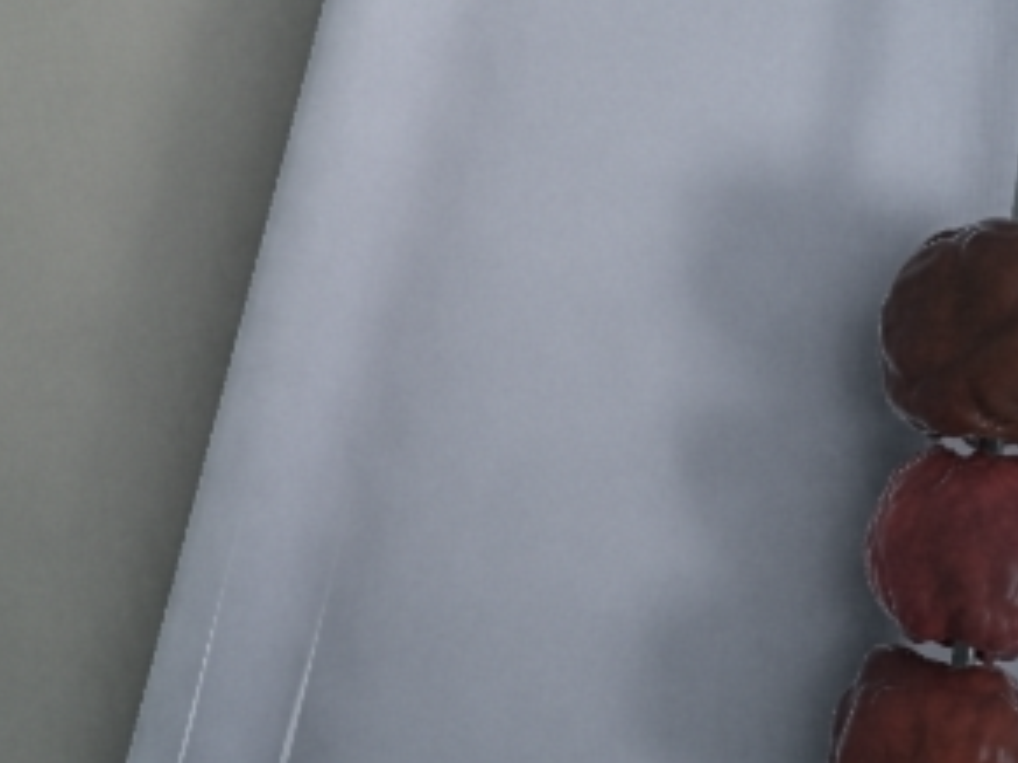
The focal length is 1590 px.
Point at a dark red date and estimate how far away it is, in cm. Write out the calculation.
Position in the image: (1002, 316)
Edge pixels: (1000, 436), (1008, 217)
Size in the image = sqrt((1008 - 1000)^2 + (436 - 217)^2) = 219 px
Real size: about 2.5 cm
Distance from the camera = focal length * real size / size in the image = 1590 * 2.5 / 219 = 18.2 cm
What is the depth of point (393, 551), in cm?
19.8
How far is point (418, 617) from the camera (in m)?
0.197
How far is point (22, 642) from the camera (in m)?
0.201
